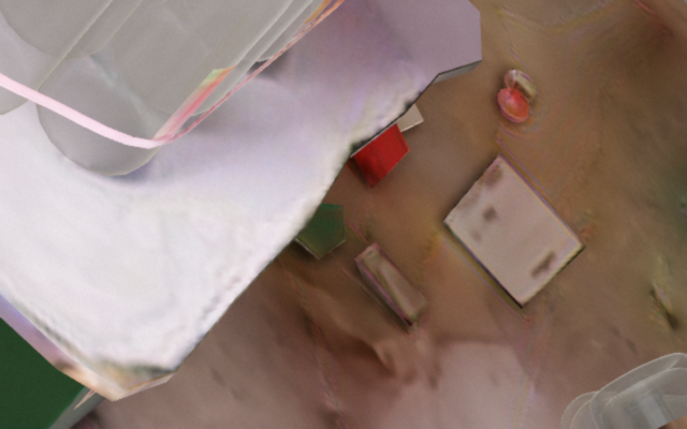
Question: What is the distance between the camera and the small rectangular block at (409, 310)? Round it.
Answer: 189 cm or so.

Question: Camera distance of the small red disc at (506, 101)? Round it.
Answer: Roughly 208 cm.

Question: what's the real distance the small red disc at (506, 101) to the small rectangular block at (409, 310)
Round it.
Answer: Looks like 26 cm.

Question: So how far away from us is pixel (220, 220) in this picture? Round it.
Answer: That's 145 cm.

